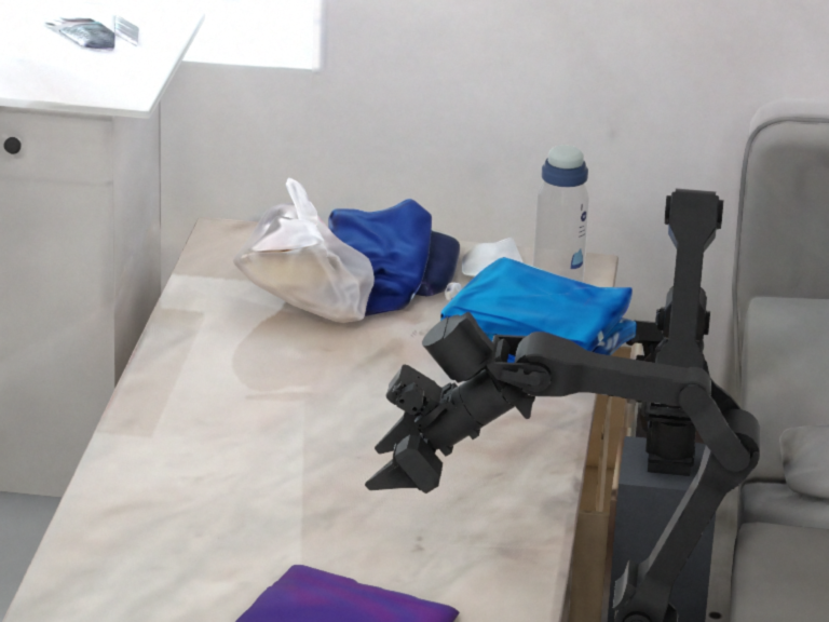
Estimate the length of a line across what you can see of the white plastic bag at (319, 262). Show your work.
Real size ≈ 21.2 cm
Edge pixels: (259, 221), (368, 296)
Apparent size = √((368 - 259)² + (296 - 221)²) = 132 px
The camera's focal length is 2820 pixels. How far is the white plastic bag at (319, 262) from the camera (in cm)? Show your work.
Distance from the camera = focal length × real size / apparent size = 2820 × 21.2 / 132 = 452.9 cm
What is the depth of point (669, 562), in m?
3.405
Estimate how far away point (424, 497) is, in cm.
391.6
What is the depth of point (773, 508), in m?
4.112
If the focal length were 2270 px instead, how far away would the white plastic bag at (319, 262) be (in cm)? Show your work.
Distance from the camera = focal length × real size / apparent size = 2270 × 21.2 / 132 = 364.6 cm
